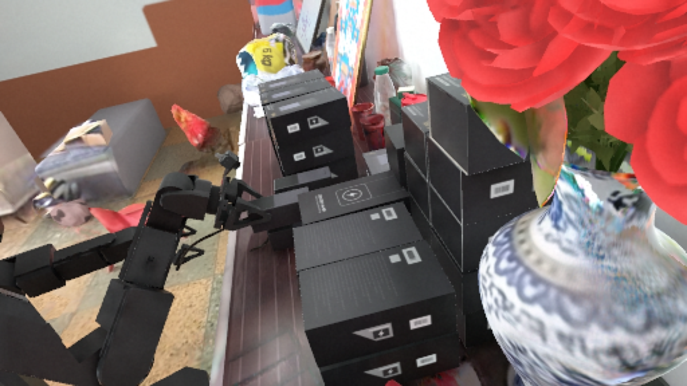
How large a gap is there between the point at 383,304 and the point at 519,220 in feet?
0.59

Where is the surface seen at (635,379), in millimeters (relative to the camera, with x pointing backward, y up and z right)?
(-301, -147, 229)

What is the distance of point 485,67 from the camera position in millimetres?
189

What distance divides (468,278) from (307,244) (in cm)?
23.3

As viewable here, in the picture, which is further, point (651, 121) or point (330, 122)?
point (330, 122)

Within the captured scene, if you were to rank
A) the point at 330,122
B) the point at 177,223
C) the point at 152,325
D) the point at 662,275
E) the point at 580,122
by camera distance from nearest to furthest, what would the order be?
1. the point at 580,122
2. the point at 662,275
3. the point at 152,325
4. the point at 177,223
5. the point at 330,122

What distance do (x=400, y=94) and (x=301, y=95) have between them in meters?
0.27

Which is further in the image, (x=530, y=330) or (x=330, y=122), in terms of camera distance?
(x=330, y=122)

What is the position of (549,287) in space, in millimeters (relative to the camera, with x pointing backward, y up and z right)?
(-317, -78, 170)

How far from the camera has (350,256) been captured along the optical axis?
53.6 centimetres

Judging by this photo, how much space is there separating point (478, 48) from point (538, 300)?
0.741 feet

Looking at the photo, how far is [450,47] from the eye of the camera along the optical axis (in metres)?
0.20

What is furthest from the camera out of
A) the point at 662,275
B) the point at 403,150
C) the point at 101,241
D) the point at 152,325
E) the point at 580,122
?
the point at 101,241

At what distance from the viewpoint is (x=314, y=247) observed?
22.33 inches

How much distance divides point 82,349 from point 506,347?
0.66 meters

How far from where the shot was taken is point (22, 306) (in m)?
0.56

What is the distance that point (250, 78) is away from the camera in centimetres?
164.1

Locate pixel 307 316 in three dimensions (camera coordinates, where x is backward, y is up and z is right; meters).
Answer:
(-0.460, -0.149, -0.043)

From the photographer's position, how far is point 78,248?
100.4 centimetres

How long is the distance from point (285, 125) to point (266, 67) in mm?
1089

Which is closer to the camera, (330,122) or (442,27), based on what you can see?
(442,27)

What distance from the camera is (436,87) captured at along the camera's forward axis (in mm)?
409

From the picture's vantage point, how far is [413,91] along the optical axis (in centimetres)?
101.5
